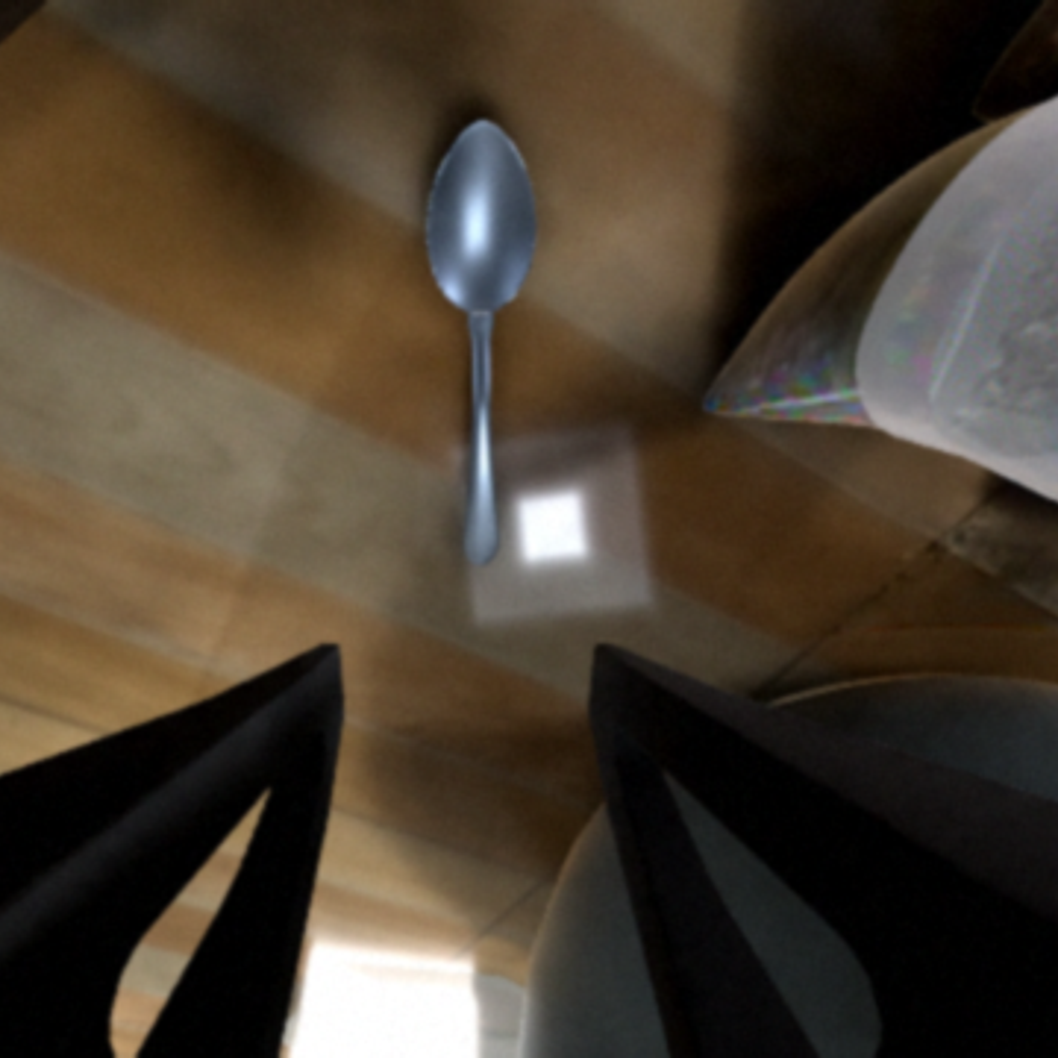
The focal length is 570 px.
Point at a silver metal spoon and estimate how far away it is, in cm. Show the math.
Position in the image: (477, 263)
Opposite edges: (481, 121), (481, 567)
Span in pixels = 567 - 121 = 446 px
True span ≈ 13.5 cm
Depth = focal length × true span / span in pixels = 570 × 13.5 / 446 = 17.3 cm
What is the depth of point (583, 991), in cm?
19.6
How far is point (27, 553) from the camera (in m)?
0.219
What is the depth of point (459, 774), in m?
0.282
